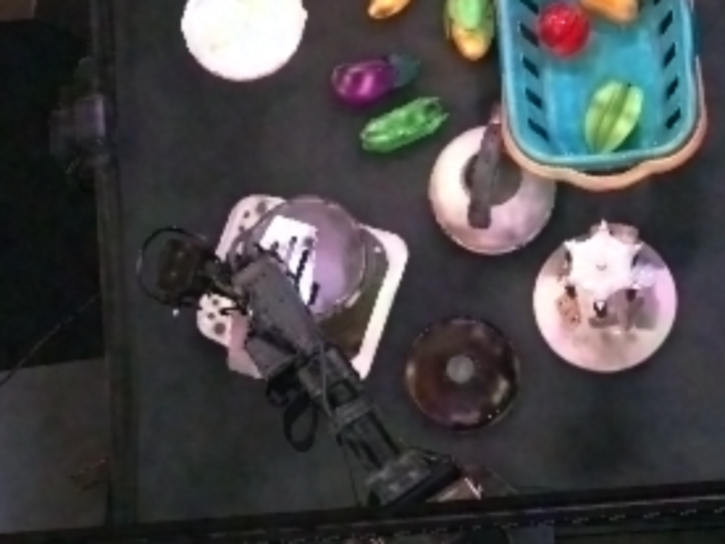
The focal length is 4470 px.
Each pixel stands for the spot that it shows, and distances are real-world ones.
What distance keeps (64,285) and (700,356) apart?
106.9 centimetres

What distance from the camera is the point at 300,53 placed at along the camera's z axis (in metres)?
4.424

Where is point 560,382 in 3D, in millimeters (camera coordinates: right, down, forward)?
(192, 107, 4339)

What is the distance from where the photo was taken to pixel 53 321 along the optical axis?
16.911 ft

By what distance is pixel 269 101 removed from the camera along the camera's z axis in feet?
14.492

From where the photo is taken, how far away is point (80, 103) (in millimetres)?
4384

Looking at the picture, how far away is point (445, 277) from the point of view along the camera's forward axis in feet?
14.331

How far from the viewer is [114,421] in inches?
171.94

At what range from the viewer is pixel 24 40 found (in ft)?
17.180

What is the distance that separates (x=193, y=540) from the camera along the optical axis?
3.029 m

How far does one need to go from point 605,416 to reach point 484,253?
200 millimetres

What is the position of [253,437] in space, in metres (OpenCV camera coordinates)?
(-0.106, 0.161, 4.352)
